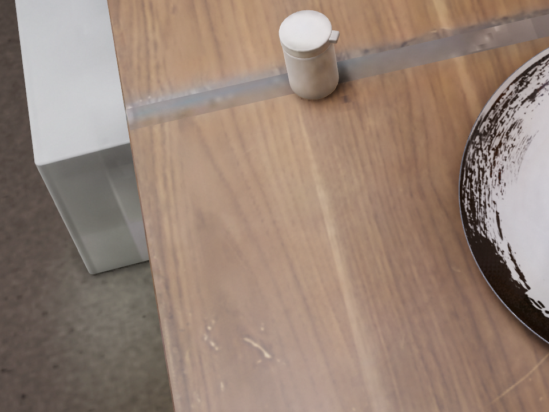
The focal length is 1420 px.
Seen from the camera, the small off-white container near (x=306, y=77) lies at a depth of ninety centimetres.
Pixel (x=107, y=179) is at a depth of one hundred seventy-three centimetres.
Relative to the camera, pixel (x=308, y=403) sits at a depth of eighty centimetres.
